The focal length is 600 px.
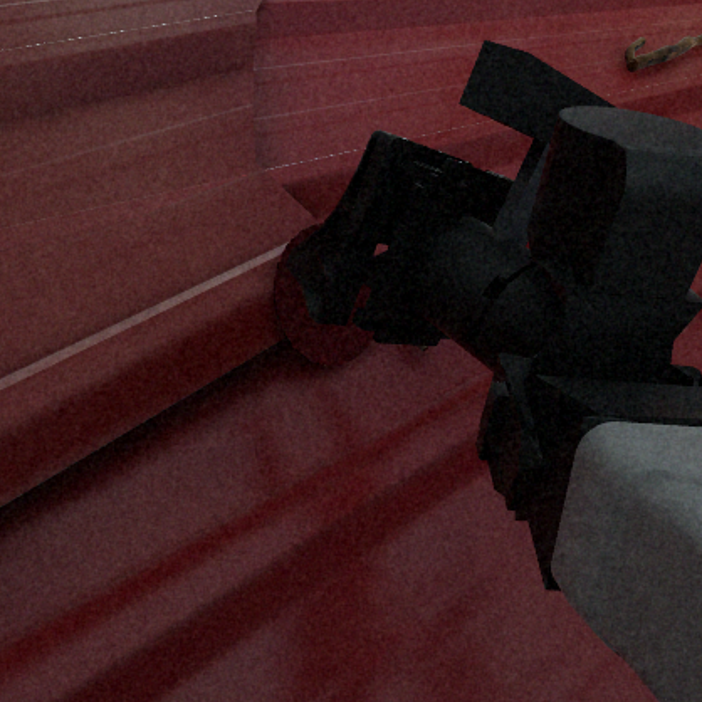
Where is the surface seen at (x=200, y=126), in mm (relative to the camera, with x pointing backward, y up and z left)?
(-534, 189, 128)

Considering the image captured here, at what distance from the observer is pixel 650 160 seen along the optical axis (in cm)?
18.5

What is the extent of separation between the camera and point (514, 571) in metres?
0.39

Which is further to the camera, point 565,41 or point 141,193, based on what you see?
point 565,41

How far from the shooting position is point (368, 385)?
0.45 metres

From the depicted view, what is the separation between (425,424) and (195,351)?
16.4cm

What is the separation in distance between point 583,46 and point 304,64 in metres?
0.52

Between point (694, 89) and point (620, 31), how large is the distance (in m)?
0.20

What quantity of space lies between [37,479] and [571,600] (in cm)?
28.0

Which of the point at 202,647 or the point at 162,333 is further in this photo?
the point at 162,333

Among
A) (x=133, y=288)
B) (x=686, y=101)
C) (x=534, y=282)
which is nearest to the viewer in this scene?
(x=534, y=282)

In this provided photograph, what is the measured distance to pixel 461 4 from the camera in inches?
34.53

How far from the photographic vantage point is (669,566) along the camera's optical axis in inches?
4.97

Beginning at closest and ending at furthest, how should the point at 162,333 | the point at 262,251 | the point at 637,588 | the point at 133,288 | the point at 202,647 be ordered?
1. the point at 637,588
2. the point at 202,647
3. the point at 162,333
4. the point at 133,288
5. the point at 262,251

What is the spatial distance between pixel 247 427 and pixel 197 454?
39mm

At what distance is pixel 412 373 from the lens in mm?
472

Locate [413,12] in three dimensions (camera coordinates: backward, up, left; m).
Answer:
(-0.829, 0.445, -0.085)

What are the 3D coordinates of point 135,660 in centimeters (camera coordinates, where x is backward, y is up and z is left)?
(-28.6, -15.3, 10.6)

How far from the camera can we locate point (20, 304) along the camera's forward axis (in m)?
0.38

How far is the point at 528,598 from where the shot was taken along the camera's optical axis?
381mm

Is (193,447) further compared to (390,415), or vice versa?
(390,415)

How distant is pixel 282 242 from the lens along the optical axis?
0.48m

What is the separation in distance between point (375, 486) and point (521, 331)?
0.17 meters
